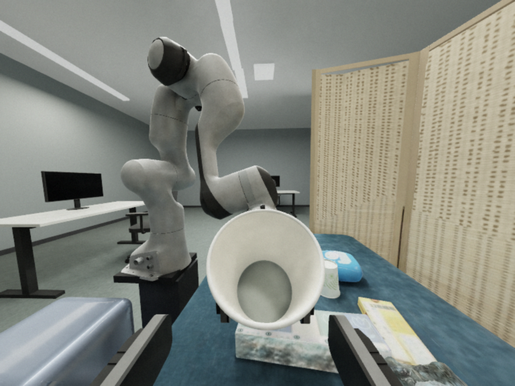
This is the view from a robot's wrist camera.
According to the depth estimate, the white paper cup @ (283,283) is 15 cm from the camera.
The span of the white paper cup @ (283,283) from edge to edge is 7 cm.
